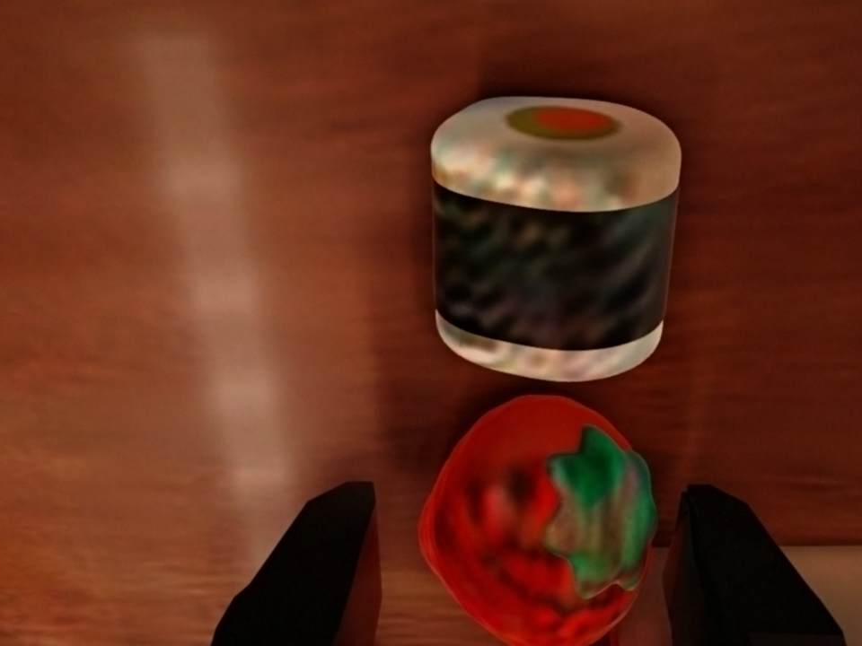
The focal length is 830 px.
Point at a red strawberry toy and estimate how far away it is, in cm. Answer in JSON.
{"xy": [524, 539], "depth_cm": 12.9}
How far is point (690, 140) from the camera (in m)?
0.14
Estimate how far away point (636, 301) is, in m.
0.12
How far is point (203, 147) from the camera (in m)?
0.14
